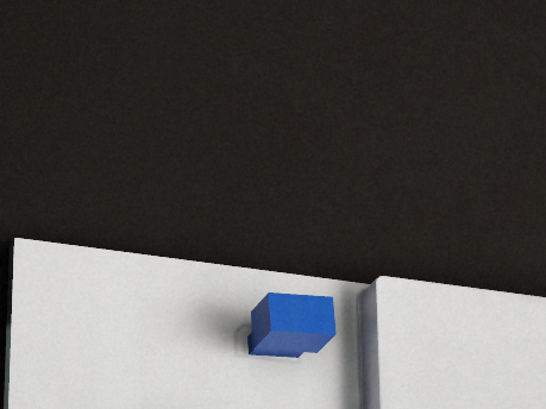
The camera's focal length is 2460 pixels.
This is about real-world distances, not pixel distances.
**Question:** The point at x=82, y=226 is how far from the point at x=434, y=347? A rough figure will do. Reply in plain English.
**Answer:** approx 12 cm

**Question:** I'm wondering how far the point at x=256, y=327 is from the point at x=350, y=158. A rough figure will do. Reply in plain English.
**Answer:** The distance is about 9 cm.

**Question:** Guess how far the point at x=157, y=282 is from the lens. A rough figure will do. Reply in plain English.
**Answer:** Approximately 75 cm.

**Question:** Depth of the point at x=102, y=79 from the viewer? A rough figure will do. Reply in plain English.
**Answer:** About 78 cm from the camera.

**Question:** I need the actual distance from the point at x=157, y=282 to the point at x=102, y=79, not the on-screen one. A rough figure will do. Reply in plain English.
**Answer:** Somewhere around 7 cm.

